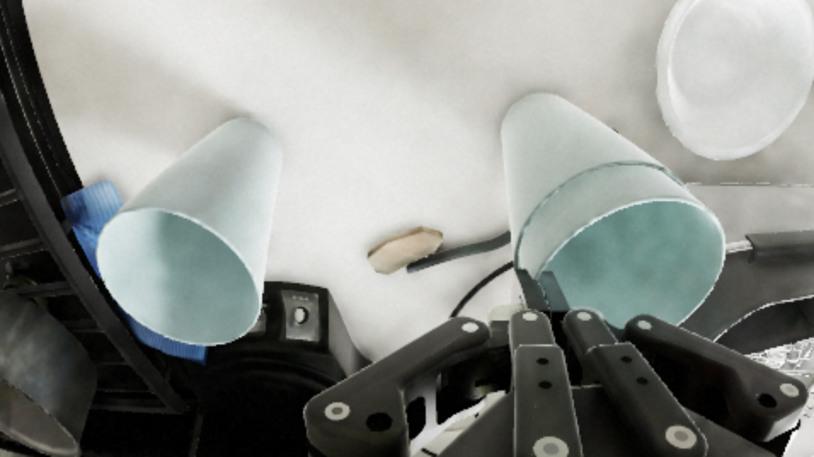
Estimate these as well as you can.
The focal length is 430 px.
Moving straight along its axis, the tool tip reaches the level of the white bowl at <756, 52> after 5.0 inches.
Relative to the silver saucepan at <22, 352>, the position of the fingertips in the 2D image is higher.
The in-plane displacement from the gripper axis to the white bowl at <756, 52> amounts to 7.5 inches to the right and 4.7 inches up.
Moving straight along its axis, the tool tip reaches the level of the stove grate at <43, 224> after 2.9 inches.
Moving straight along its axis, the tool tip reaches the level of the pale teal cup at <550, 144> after 1.8 inches.
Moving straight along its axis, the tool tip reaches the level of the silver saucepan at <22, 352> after 1.7 inches.
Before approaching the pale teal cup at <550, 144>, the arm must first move 0.6 inches to the right and 1.9 inches up.
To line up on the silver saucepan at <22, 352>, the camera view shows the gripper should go down.
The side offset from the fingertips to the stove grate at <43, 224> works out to 13.9 inches to the left.
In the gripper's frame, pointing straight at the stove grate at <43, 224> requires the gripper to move up.
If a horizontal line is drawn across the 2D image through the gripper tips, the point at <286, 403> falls below it.
